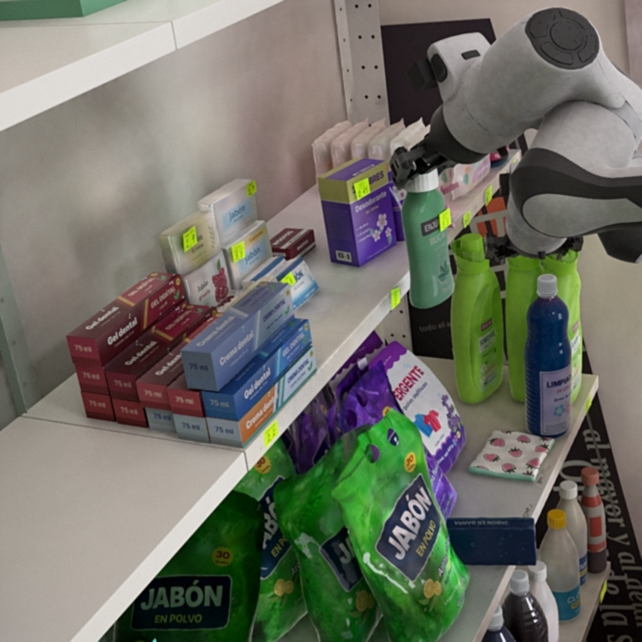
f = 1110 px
Operator: Across, is the blue liquid bottle at column 545, row 342 bigger than 0.1 m? Reply YES or NO.
Robot: NO
Operator: Could you tell me how long the green mouthwash bottle at column 422, row 258 is in the real world? [m]
Robot: 0.14 m
